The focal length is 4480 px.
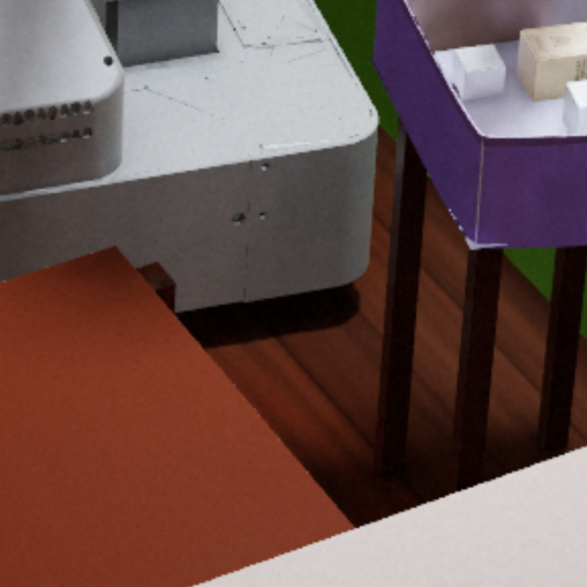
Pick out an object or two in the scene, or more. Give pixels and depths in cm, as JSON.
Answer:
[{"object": "wooden chair", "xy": [114, 443], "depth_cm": 377.1}, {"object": "beige box", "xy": [585, 49], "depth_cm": 421.2}, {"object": "stool", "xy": [409, 224], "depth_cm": 434.4}]

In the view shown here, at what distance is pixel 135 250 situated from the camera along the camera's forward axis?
457.3 centimetres

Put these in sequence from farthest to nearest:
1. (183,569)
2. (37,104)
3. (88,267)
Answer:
(37,104) > (88,267) > (183,569)

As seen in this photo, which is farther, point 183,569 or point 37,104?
point 37,104

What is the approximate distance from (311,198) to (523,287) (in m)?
0.310

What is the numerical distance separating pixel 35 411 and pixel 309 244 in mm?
889

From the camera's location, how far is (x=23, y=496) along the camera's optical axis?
371.4cm

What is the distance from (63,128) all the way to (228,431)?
0.741m

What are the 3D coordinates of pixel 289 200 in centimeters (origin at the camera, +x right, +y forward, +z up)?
(-0.4, 459.8, 9.6)

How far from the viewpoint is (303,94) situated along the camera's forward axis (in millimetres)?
4637

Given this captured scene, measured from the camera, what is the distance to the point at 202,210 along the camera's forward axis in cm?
456.8

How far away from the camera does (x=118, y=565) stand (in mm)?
3654

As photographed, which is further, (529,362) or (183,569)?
(529,362)

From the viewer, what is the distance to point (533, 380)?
4.676 metres

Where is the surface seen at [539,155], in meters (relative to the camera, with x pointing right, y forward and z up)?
(0.219, 3.996, 0.123)

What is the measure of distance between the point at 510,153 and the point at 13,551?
63.3 cm

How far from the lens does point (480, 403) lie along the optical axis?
4217 mm

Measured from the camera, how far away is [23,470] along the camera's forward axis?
3.740 metres
